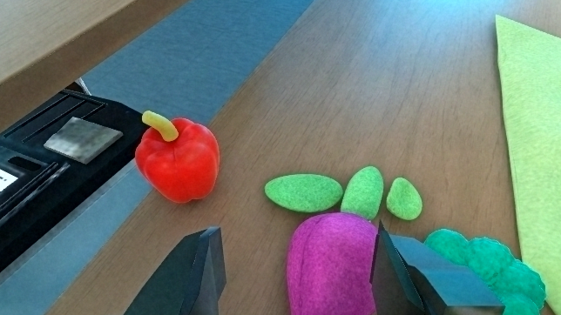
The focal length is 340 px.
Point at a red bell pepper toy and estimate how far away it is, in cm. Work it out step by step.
Position in the image: (172, 165)
Edges: (135, 150), (218, 168)
Span in pixels = sqrt((218 - 135)^2 + (168 - 150)^2) = 85 px
Actual span ≈ 4.7 cm
Depth = focal length * actual span / span in pixels = 340 * 4.7 / 85 = 18.8 cm
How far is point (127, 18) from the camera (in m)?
0.182
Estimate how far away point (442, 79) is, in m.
0.303
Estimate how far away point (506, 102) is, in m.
0.273
